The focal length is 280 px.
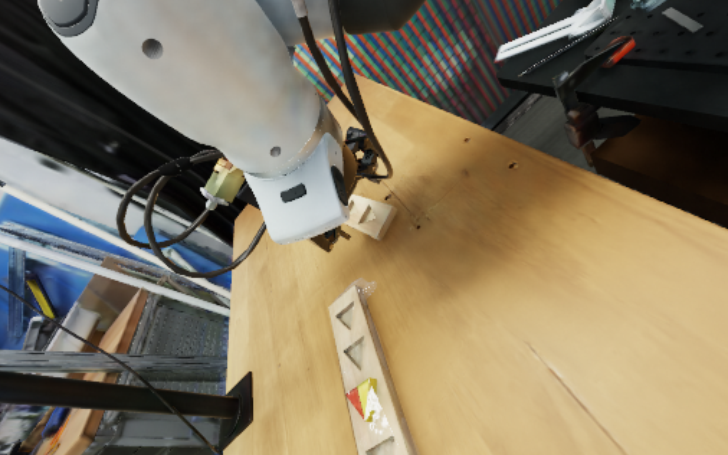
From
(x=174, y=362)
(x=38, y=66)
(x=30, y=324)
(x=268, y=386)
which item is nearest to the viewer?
(x=268, y=386)

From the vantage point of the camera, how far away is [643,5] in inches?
14.56

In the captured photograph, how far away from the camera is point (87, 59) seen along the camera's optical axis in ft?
0.361

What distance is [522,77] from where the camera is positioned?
18.91 inches

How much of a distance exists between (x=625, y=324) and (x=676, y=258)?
0.186 feet

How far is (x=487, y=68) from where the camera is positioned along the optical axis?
117.1 centimetres

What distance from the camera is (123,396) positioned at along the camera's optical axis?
1.146 feet

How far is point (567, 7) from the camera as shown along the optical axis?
0.478 meters

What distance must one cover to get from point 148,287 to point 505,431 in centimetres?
130.7

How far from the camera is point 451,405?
10.31 inches

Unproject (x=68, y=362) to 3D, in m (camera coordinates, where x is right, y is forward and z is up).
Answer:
(-0.825, 0.765, -0.367)

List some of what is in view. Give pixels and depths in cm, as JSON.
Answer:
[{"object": "bare wooden block", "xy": [360, 219], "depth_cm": 43.9}, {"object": "white bracket", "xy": [599, 13], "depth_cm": 41.5}]

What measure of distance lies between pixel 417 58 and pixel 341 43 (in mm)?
1098

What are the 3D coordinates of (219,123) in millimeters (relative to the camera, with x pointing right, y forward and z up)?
(-80, 147, 58)

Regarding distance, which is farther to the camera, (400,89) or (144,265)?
(144,265)

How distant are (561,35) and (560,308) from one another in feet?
1.535

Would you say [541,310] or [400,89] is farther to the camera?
[400,89]

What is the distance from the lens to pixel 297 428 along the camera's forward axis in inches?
14.40
